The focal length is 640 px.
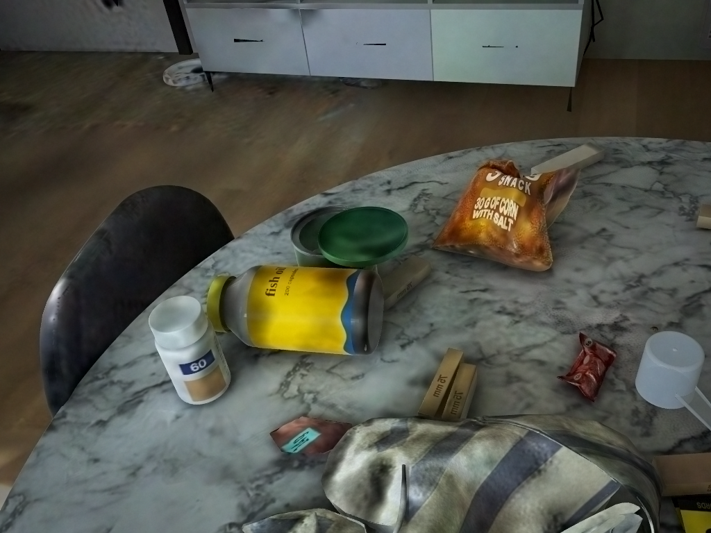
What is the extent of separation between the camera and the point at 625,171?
0.792 meters

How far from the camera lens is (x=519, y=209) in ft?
2.090

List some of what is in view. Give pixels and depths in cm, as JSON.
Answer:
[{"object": "small white measuring scoop", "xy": [668, 370], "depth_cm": 50.3}, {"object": "reddish-brown packet", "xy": [300, 432], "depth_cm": 53.9}, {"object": "snack bag", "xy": [513, 236], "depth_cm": 64.7}, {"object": "green lid", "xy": [368, 229], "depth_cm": 64.8}]

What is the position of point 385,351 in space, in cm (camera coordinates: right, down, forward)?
(2.9, 8.1, 61.4)

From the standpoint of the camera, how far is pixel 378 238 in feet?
2.083

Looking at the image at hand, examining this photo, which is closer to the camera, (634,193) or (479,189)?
(479,189)

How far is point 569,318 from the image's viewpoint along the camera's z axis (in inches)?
24.30

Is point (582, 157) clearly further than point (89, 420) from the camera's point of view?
Yes

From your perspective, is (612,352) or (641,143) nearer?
(612,352)

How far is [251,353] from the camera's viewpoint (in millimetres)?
633

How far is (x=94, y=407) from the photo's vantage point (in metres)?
0.605

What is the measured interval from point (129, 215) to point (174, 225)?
0.258 feet

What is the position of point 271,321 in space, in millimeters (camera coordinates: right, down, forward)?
(-76, 50, 581)

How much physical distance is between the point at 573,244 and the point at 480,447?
326 millimetres

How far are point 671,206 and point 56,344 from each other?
0.671 meters

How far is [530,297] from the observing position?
646 mm

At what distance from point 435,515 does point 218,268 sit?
423 millimetres

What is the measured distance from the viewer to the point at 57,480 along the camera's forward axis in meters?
0.547
